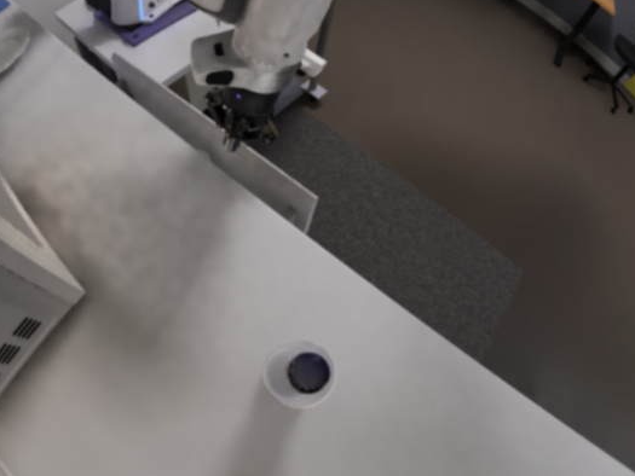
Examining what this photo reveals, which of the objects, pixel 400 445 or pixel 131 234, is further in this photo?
pixel 131 234

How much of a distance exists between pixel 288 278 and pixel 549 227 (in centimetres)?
177.1

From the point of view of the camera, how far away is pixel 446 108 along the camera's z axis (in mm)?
1904

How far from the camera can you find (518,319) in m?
1.49

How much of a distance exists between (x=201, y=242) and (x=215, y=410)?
0.23 meters

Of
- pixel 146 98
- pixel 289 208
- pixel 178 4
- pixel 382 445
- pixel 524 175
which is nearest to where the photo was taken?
pixel 382 445

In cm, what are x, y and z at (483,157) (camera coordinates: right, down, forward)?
(88.7, -42.3, 180.9)

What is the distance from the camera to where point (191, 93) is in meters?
0.99

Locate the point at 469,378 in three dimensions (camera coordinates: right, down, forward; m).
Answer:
(0.218, 0.205, 0.477)

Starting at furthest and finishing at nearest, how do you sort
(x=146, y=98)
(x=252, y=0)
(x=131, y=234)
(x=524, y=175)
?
(x=524, y=175) > (x=146, y=98) > (x=131, y=234) > (x=252, y=0)

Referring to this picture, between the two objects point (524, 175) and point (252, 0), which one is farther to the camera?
point (524, 175)

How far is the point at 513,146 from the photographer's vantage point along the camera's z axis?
6.183 feet

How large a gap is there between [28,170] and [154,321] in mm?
357

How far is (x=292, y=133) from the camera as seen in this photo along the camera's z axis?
5.495ft

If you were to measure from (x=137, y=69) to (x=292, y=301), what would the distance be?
60.1 centimetres

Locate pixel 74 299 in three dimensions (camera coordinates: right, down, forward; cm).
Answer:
(-31.3, 8.2, 40.2)

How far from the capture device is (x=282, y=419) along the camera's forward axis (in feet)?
1.40

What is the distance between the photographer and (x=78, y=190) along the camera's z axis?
0.49 metres

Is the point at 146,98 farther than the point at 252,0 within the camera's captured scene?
Yes

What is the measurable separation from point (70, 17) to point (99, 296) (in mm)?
973

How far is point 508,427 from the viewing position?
1.491 ft

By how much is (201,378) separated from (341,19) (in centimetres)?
229.7

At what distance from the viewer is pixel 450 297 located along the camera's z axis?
1.49 metres
